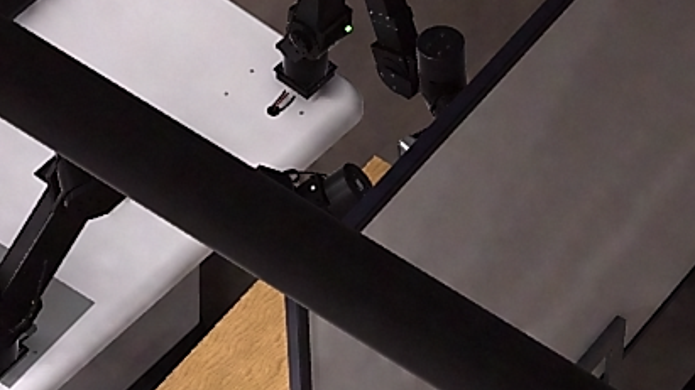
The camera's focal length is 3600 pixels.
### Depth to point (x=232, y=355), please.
4.6 m.

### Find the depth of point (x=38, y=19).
4.9 m.

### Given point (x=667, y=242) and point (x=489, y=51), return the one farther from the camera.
Point (x=489, y=51).

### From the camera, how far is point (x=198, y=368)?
4.6 m.

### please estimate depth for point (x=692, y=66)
4.3 m.

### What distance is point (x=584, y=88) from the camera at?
4.0 m.

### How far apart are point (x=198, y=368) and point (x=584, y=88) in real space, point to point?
0.8 m.

